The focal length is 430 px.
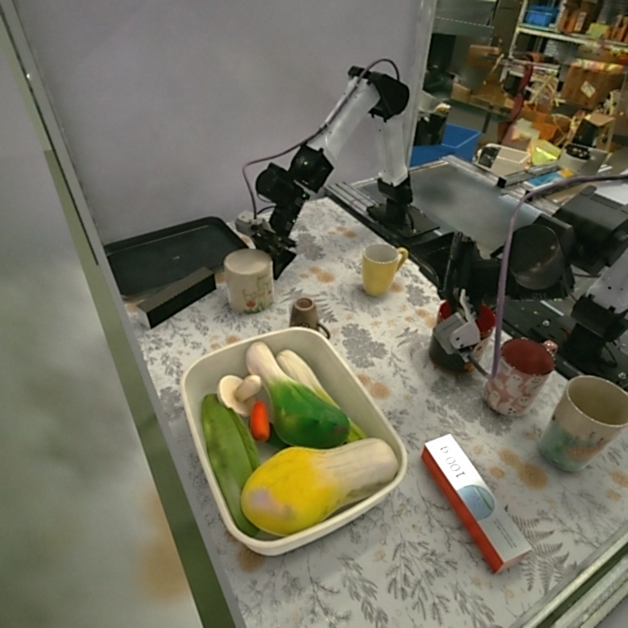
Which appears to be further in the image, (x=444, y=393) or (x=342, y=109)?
(x=342, y=109)

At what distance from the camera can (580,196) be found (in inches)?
20.98

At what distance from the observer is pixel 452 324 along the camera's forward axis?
54.3cm

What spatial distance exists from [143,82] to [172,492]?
3.999 ft

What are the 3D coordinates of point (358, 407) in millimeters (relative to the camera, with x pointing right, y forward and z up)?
(75, 728, -158)

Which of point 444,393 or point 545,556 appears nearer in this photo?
point 545,556

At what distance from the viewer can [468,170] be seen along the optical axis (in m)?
1.59

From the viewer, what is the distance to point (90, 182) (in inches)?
42.84

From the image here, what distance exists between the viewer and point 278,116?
48.90 inches

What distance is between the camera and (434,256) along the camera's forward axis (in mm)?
615

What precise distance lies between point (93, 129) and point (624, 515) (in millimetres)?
1292

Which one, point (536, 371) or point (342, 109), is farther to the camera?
point (342, 109)

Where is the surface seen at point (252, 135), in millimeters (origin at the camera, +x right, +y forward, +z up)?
(-177, 1234, 512)

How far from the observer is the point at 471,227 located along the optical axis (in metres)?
1.27

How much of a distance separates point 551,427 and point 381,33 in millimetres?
1164

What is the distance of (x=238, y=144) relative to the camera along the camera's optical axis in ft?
4.03

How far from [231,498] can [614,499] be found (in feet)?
1.91
